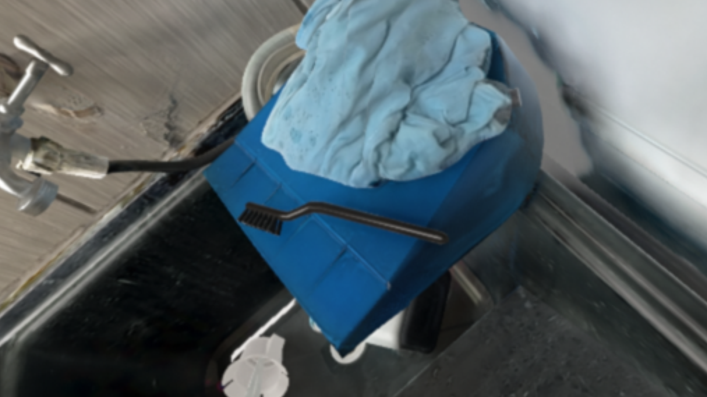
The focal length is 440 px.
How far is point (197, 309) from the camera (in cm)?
60.7
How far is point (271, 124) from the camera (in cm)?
30.3
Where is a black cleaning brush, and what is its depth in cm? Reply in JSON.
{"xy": [260, 222], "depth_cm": 31.8}
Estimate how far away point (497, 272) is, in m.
0.476
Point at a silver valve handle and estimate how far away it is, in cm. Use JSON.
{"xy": [24, 45], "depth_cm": 29.5}
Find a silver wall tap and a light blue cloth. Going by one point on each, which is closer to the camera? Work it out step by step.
Silver wall tap: pixel (0, 126), depth ≈ 30.2 cm
Light blue cloth: pixel (354, 107), depth ≈ 27.2 cm
Depths: 27.2 < 30.2
Closer to the camera: light blue cloth
